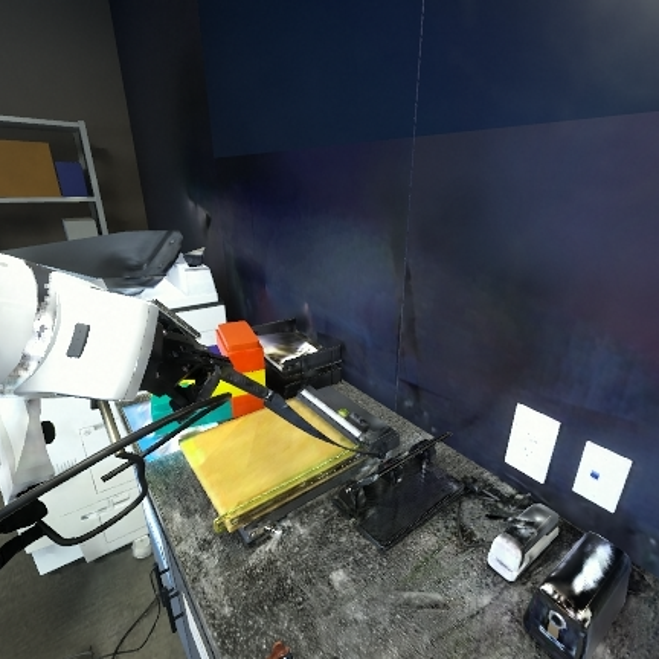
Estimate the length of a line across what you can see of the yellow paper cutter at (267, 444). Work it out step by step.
Actual size ≈ 42.2 cm
Edge pixels: (204, 490), (339, 393)
Apparent size = sqrt((339 - 204)^2 + (490 - 393)^2) = 166 px
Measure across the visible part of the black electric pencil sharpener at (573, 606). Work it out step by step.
Actual size ≈ 18.4 cm
Edge pixels: (545, 649), (614, 546)
Apparent size = sqrt((614 - 545)^2 + (649 - 546)^2) = 124 px
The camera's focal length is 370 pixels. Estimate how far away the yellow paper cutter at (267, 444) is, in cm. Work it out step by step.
Distance = focal length * actual size / apparent size = 370 * 42.2 / 166 = 94.1 cm
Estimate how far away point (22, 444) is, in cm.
25.7
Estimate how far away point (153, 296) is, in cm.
142.8
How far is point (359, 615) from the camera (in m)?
0.578
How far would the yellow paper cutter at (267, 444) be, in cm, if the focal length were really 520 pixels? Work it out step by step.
Distance = focal length * actual size / apparent size = 520 * 42.2 / 166 = 132.2 cm
